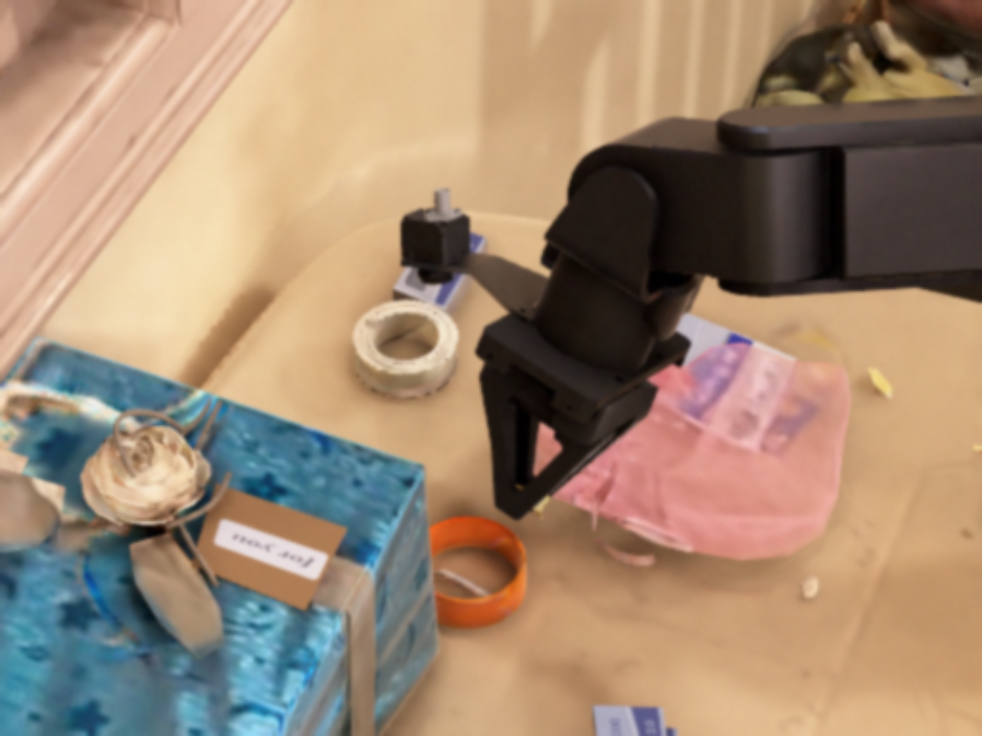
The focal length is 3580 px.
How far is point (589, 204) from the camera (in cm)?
160.5
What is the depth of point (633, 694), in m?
1.70
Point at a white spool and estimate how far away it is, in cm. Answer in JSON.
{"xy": [413, 322], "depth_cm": 186.4}
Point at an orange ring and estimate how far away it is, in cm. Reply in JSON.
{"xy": [493, 602], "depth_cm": 172.2}
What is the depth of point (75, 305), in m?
1.74
